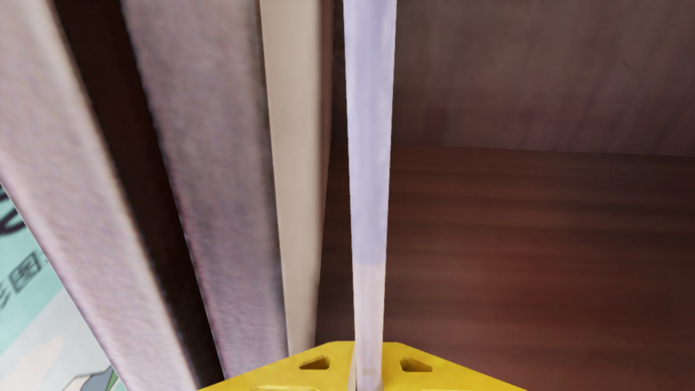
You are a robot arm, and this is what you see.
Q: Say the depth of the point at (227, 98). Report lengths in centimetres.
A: 6.9 centimetres
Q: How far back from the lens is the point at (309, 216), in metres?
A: 0.177 metres
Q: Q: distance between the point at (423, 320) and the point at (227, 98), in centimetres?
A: 24.1 centimetres
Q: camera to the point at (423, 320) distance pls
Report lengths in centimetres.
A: 28.4 centimetres
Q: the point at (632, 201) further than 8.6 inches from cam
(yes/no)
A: yes
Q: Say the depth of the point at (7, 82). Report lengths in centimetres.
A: 5.7 centimetres
